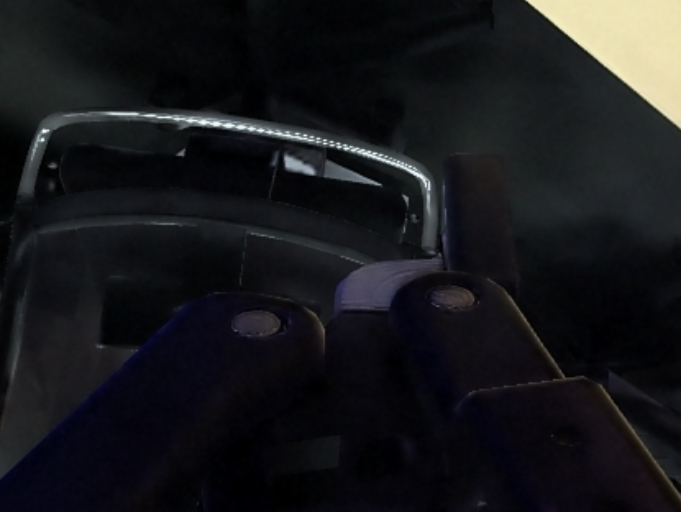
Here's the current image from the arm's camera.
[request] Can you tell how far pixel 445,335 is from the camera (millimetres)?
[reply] 117 millimeters
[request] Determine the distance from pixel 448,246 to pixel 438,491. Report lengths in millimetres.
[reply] 29 millimeters
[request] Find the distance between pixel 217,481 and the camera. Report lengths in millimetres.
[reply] 121 millimeters
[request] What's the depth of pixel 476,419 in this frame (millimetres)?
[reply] 99 millimeters
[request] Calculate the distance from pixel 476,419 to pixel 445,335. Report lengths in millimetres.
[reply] 19 millimeters
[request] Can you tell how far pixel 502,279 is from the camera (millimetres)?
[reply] 132 millimeters
